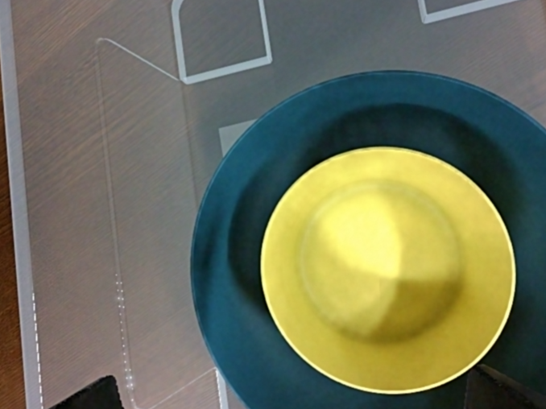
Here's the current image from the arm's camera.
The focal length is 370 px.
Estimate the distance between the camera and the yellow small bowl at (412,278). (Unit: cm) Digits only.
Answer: 21.7
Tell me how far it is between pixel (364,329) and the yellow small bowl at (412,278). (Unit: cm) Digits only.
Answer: 4.2
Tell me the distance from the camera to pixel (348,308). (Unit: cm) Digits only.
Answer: 22.5
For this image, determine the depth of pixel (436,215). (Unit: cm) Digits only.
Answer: 21.5
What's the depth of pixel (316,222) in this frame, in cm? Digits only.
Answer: 23.2
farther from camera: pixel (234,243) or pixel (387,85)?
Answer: pixel (234,243)
